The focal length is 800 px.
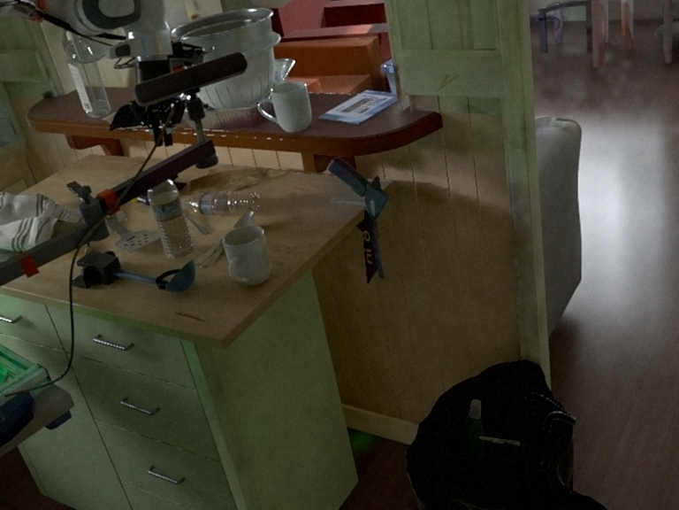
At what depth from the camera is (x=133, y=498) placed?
2074 millimetres

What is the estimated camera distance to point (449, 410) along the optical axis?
6.433 feet

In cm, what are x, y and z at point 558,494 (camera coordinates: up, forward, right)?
(-56.5, 190.1, 51.7)

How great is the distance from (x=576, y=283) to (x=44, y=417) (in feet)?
6.339

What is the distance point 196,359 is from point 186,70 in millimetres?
634

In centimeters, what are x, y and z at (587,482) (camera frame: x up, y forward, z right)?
(-62.2, 219.8, 67.8)

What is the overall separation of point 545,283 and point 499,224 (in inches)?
28.76

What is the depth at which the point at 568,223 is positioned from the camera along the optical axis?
102.21 inches

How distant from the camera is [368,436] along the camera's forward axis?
8.222 ft

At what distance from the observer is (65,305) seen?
168.4 centimetres

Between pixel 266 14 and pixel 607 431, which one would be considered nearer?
pixel 266 14

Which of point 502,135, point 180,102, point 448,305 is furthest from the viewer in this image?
point 448,305

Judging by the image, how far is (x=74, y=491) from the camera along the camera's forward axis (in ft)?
7.397

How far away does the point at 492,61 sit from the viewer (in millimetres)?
1656

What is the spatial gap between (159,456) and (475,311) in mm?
850

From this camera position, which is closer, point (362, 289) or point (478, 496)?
point (478, 496)

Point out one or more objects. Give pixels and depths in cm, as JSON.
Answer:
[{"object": "clear plastic water bottle", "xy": [163, 203], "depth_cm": 167.8}, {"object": "dark clamp", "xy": [370, 189], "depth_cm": 177.2}, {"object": "drawer", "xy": [114, 386], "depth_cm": 182.2}, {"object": "white cup", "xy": [255, 266], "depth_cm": 156.7}]

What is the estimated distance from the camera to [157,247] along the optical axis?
5.978 ft
